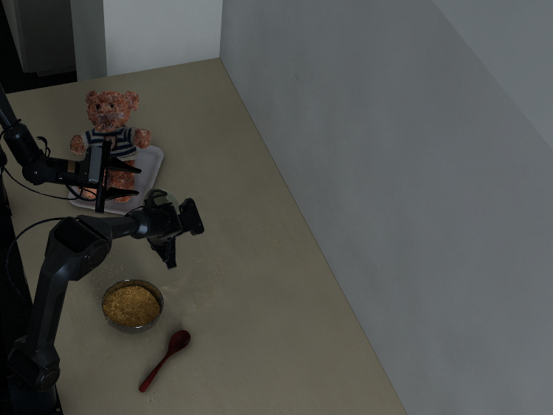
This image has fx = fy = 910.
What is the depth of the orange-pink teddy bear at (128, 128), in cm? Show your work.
Physical size: about 16.6 cm
Endpoints: (89, 120), (151, 133)
Apparent size = sqrt((151 - 89)^2 + (133 - 120)^2) = 63 px
Distance = focal length * physical size / apparent size = 910 * 16.6 / 63 = 239.8 cm
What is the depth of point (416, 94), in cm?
159.0
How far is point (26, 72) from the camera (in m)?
3.802
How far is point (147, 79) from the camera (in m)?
2.602
